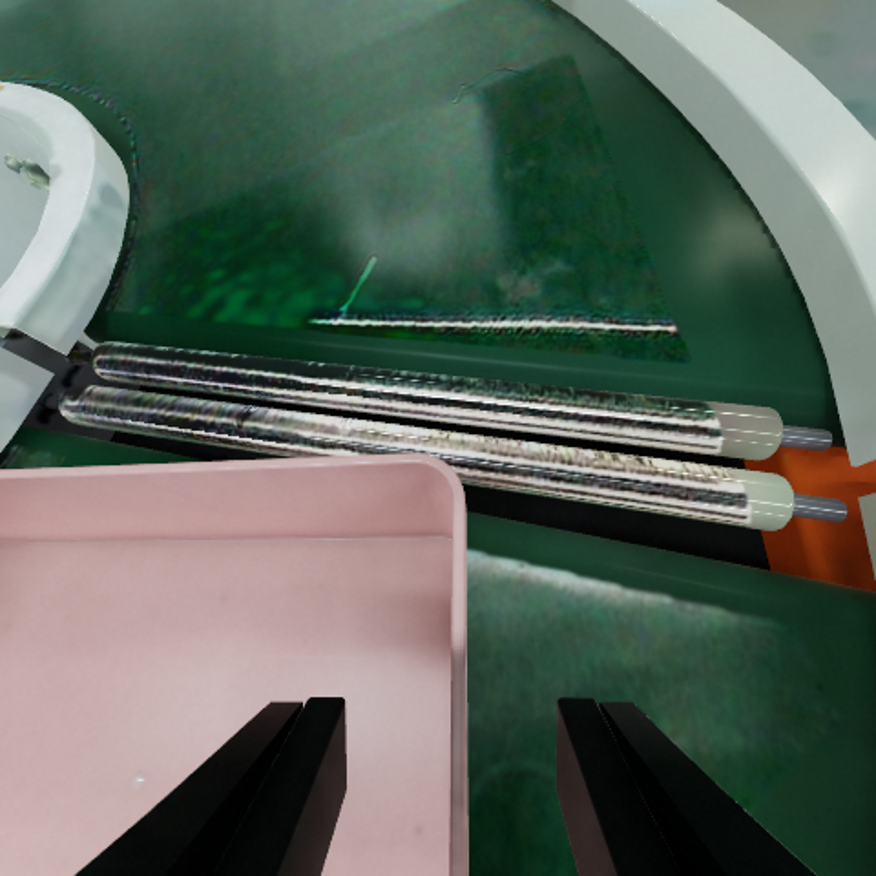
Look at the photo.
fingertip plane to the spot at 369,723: 8.3 cm
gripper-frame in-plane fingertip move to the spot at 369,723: left by 3.8 cm; down by 7.4 cm
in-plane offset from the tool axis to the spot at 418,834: left by 1.5 cm; down by 10.5 cm
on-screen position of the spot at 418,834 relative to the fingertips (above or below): below
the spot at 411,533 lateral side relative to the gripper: left
